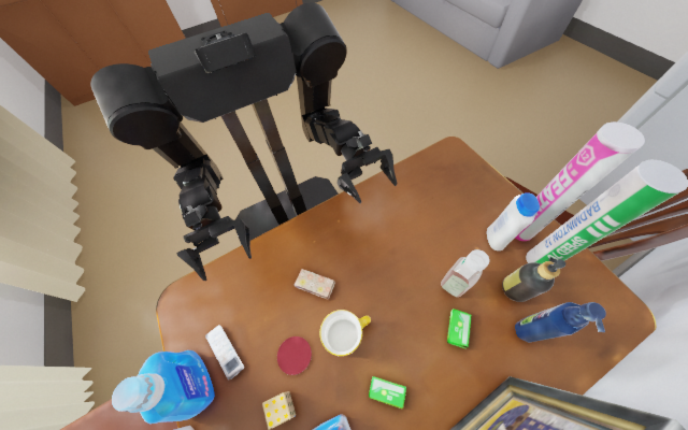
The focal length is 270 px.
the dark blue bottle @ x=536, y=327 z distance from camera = 62cm
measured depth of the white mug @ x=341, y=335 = 73cm
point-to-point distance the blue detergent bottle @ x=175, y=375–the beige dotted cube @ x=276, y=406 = 23cm
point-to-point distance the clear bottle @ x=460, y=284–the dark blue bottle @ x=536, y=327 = 18cm
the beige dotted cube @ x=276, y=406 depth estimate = 62cm
